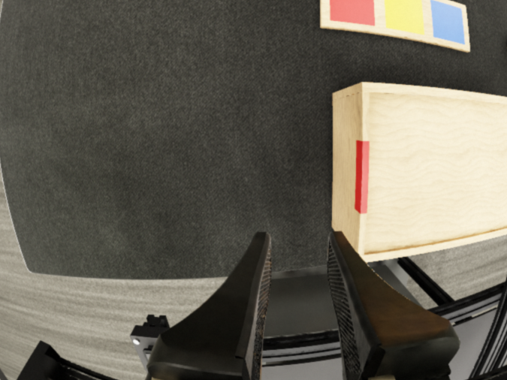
Q: Compute the distance along the gripper's forward axis from the finger tips to the wooden box at x=346, y=134. Roughly is fine.
A: 15 centimetres
Q: How much more forward travel do the fingers need to be level with the surface at x=373, y=107? Roughly is fine.
A: 12 centimetres
Q: Side offset from my fingertips to the wooden box at x=346, y=134? Roughly is fine.
A: 5 centimetres right
Q: Whether the surface at x=373, y=107 is to the gripper's right.
A: Yes
